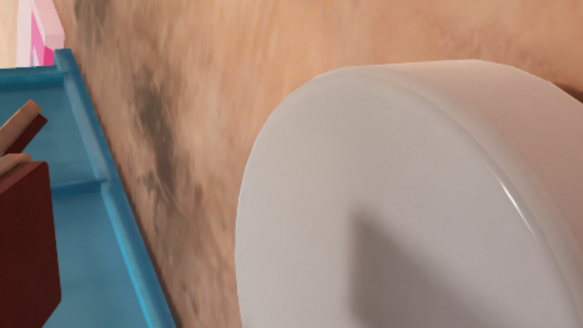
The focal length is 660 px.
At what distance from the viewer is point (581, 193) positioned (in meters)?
0.106

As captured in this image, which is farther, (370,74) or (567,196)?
(370,74)

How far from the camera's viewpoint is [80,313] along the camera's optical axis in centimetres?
41.3

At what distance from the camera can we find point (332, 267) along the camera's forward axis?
147 millimetres

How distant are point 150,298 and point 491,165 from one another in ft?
1.146

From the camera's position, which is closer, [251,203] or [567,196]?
[567,196]

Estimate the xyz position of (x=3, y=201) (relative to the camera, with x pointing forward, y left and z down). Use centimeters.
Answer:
(8.6, 3.7, 0.5)

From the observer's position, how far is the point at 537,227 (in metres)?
0.100

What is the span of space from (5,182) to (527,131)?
8.2 cm

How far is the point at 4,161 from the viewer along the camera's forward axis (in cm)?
9.7

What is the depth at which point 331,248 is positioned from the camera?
14.6cm

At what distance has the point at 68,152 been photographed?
0.501 m

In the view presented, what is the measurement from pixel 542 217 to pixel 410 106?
1.22 inches

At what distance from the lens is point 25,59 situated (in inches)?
27.23

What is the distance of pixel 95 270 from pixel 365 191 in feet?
1.121

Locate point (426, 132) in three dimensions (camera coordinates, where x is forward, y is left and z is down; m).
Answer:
(0.116, -0.024, -0.005)

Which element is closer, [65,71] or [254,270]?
[254,270]
